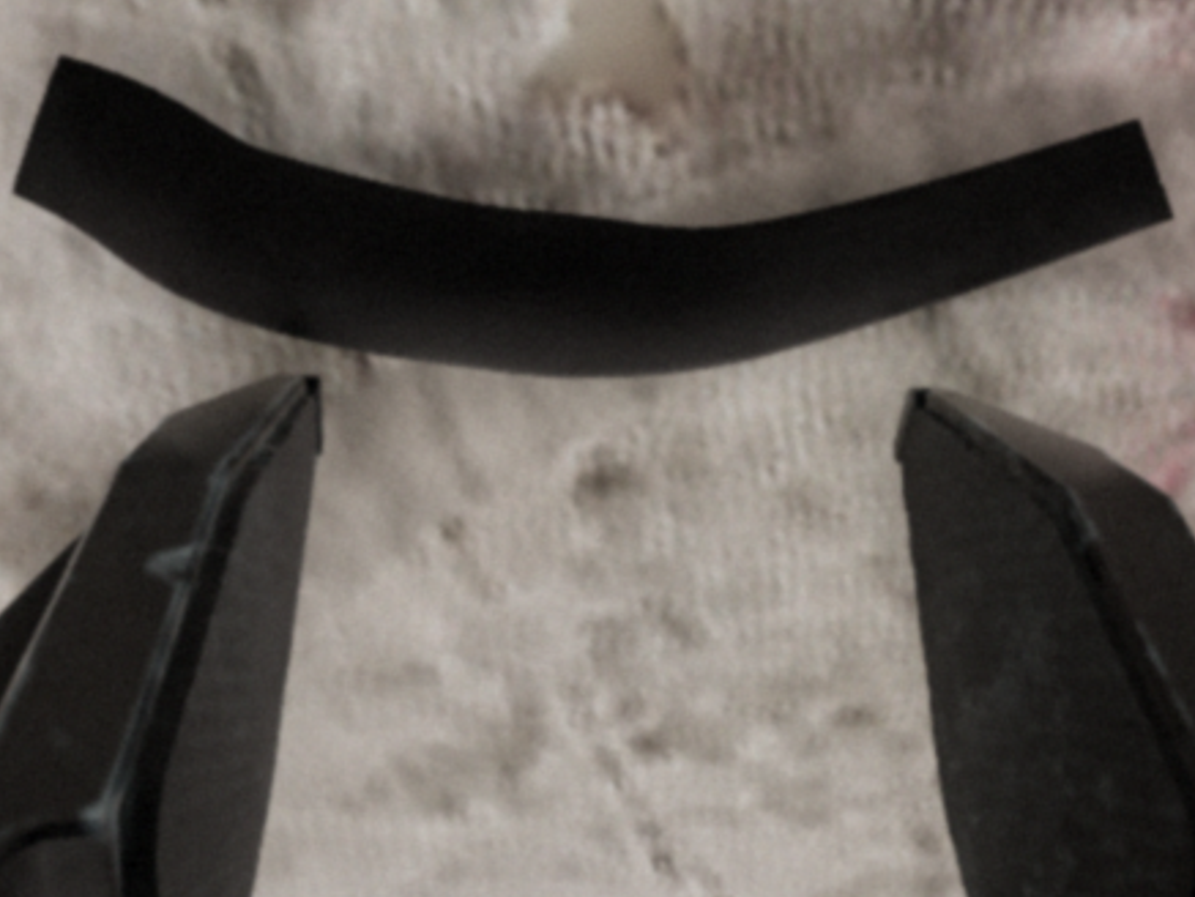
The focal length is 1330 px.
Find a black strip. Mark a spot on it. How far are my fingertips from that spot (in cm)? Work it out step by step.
Where the fingertips would meet: at (608, 395), depth ≈ 10.6 cm
Black strip: at (805, 288), depth ≈ 9.8 cm
Forward = object depth − fingertip depth = 9.8 − 10.6 = -0.8 cm
Right of the fingertips ≈ 1.4 cm
Down from the fingertips ≈ -0.8 cm
Distance = √(forward² + right² + down²) = √((-0.8)² + 1.4² + (-0.8)²) = 1.8 cm
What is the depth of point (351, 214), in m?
0.10
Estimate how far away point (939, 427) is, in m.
0.10
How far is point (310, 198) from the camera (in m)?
0.09
